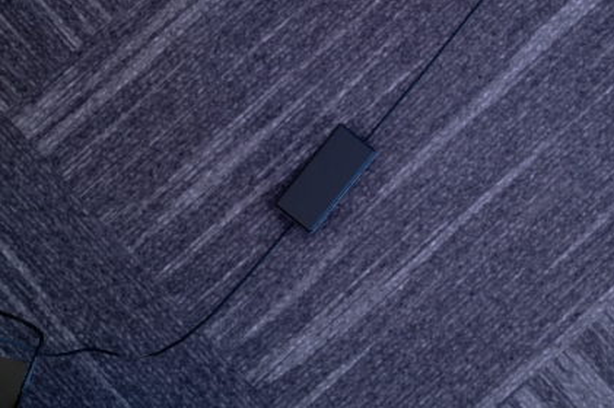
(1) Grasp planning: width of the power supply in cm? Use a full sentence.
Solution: The breadth of the power supply is about 5 cm.
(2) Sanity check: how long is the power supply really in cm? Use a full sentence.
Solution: The longest measurement of the power supply is around 12 cm.
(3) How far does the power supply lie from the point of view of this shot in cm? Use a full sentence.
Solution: The depth of the power supply is 353 cm.
